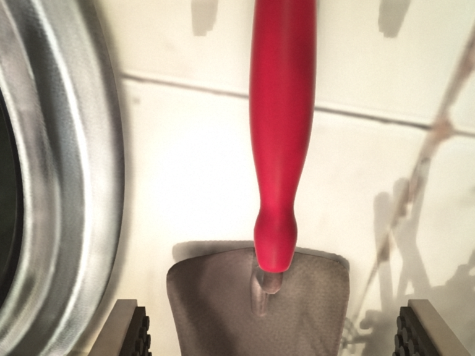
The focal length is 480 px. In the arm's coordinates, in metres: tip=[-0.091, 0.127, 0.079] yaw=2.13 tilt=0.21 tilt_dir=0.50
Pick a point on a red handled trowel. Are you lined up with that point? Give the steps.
Red handled trowel: pixel (207, 314)
Where the gripper would land: (263, 202)
Gap right in the picture ≈ -0.022 m
Gap up in the picture ≈ -0.070 m
Picture right, in the arm's axes = (cos(yaw), sin(yaw)) = (cos(2.13), sin(2.13)) = (-0.531, 0.848)
Picture up, in the arm's axes = (-sin(yaw), cos(yaw)) = (-0.848, -0.531)
Move = gap right * picture right + gap up * picture up = -0.022 * (-0.531, 0.848) + (-0.070) * (-0.848, -0.531) = (0.071, 0.019) m
Goal = tip + move = (-0.091, 0.127) + (0.071, 0.019) = (-0.020, 0.146) m
Distance to move = sqrt(0.071^2 + 0.019^2) = 0.073 m
Lined up (within 0.02 m)? 0.073 >= 0.02, so no
